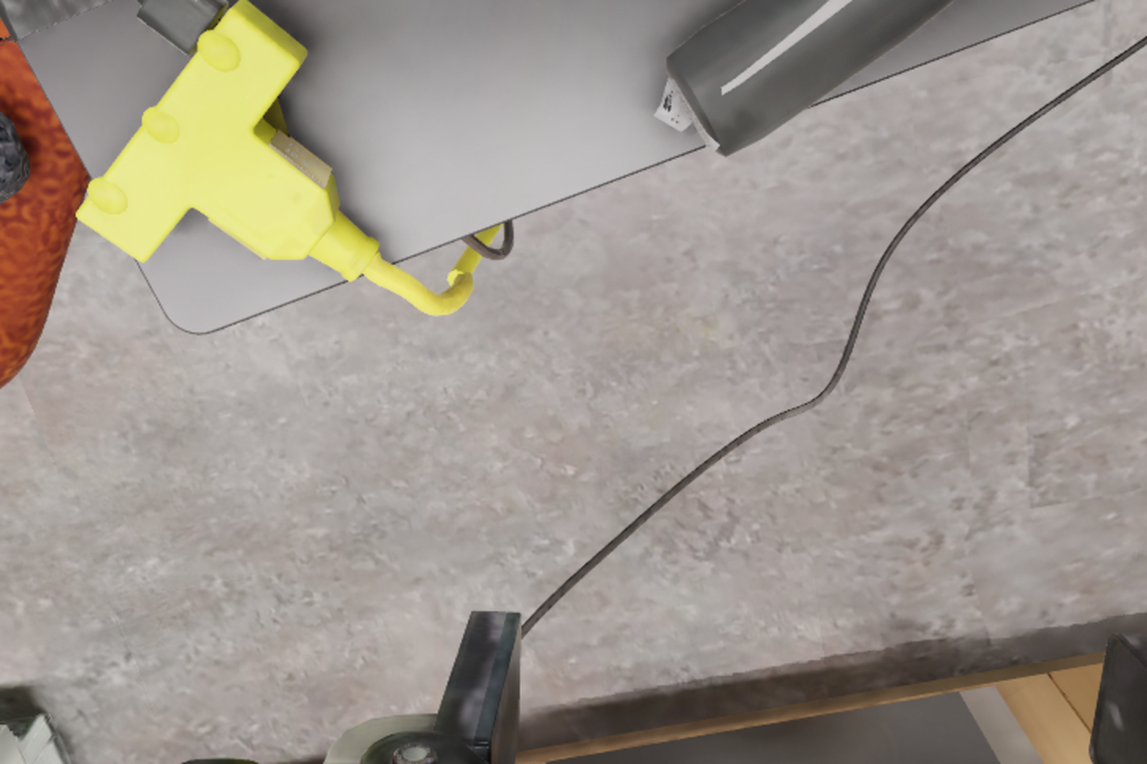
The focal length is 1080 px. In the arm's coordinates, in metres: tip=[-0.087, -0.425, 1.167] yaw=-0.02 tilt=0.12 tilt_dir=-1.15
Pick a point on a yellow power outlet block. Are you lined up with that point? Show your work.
Yellow power outlet block: at (274, 213)
Going straight down, the gripper lands at: (594, 98)
Error right in the image ≈ -0.153 m
Error up in the image ≈ 0.010 m, ignoring height (the point only appears below the landing spot because of the viewpoint)
Image right, in the arm's axes = (cos(yaw), sin(yaw)) = (cos(-0.02), sin(-0.02)) = (1.000, -0.020)
Image up, in the arm's axes = (-sin(yaw), cos(yaw)) = (0.020, 1.000)
Move = error right · image right + error up · image up = -0.153 · (1.000, -0.020) + 0.010 · (0.020, 1.000) = (-0.153, 0.013) m
Target = tip + move = (-0.087, -0.425) + (-0.153, 0.013) = (-0.240, -0.412) m
Length of the move = √((-0.153)² + 0.013²) = 0.154 m
Lined up (within 0.02 m)? 0.154 ≥ 0.02, so no
